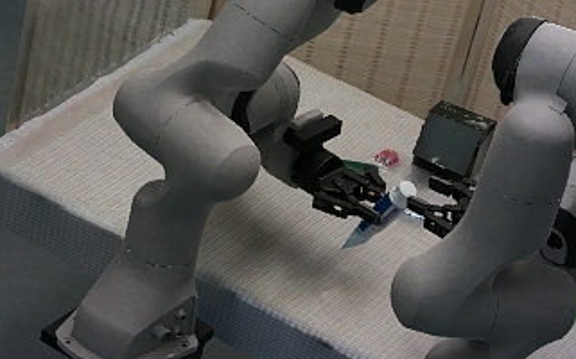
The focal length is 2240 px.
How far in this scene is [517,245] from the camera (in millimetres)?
2877

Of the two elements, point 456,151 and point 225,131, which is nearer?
point 225,131

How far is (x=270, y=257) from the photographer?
11.723ft

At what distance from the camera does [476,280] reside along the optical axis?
9.527ft

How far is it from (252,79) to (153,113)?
0.484ft

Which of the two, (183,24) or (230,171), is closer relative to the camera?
(230,171)

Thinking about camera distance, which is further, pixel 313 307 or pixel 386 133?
pixel 386 133

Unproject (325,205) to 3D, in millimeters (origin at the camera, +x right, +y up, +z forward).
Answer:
(59, -40, 3487)

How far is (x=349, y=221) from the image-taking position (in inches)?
146.21

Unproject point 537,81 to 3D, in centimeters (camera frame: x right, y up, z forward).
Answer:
(31.7, 12.4, 284.8)

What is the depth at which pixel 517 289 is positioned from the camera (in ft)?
9.670

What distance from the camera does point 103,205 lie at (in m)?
3.598

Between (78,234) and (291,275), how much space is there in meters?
0.350

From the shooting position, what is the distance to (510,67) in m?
2.861

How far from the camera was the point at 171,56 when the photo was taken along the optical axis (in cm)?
404.6

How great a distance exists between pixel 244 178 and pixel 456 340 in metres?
0.366

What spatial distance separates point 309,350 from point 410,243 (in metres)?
0.343
